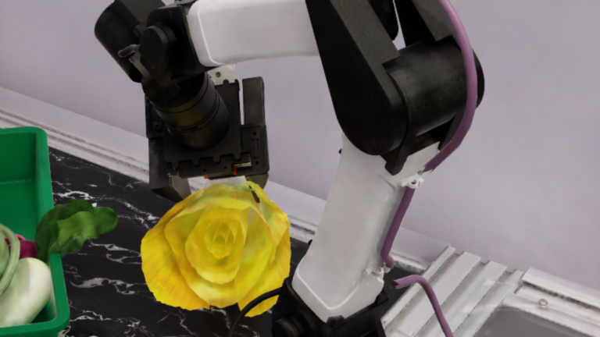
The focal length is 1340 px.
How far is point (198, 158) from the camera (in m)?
1.26
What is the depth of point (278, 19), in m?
1.01
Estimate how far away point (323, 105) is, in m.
1.48
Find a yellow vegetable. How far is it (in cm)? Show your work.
Pixel: (240, 260)
Edges: (156, 300), (278, 207)
Apparent size = √((278 - 156)² + (300 - 207)²) = 153 px
Actual size ≈ 14.6 cm
Distance = focal length · actual size / apparent size = 1340 · 14.6 / 153 = 127.9 cm
